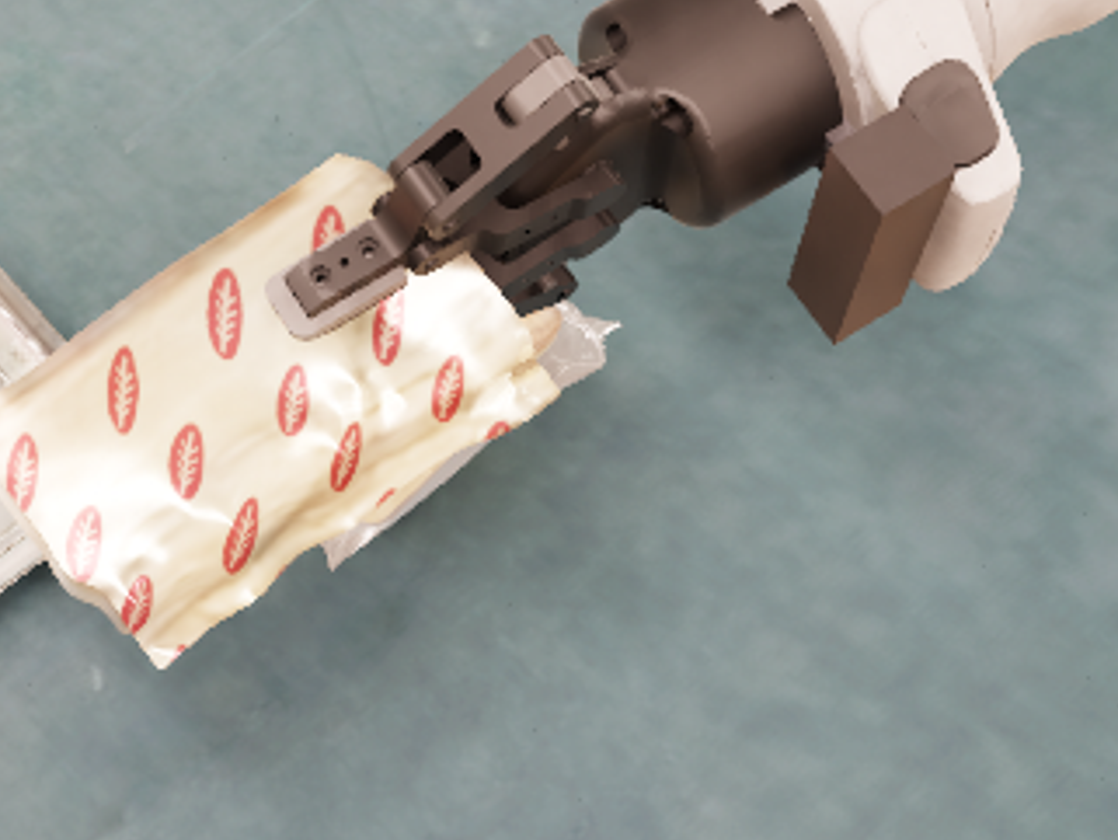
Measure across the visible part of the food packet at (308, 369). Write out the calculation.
Actual size ≈ 15.1 cm
Endpoints: (41, 551), (473, 258)
Size in pixels = √((473 − 41)² + (551 − 258)²) = 522 px
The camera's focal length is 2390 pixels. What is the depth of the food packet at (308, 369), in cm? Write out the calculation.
Depth = focal length × actual size / size in pixels = 2390 × 15.1 / 522 = 69.1 cm
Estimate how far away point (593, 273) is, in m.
0.89
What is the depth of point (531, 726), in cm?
82.6
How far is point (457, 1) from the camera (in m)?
0.94
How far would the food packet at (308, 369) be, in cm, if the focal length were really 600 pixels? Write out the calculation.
Depth = focal length × actual size / size in pixels = 600 × 15.1 / 522 = 17.4 cm
